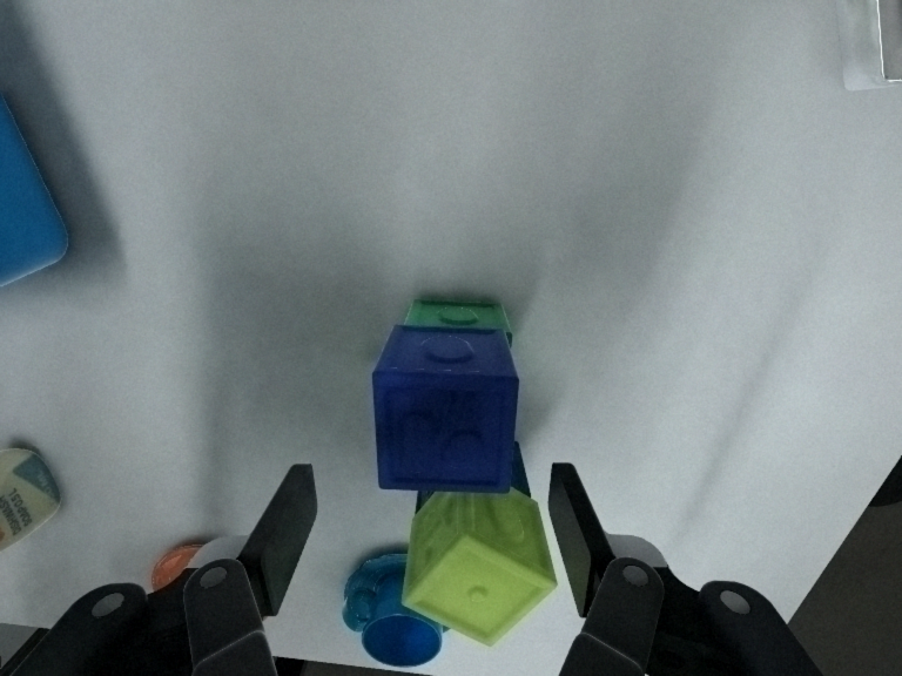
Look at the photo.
the blue block near [450, 420]_width	53 mm
the light green block near [502, 539] or the blue cup in front	The light green block
the blue block near [450, 420] range from camera	156 mm
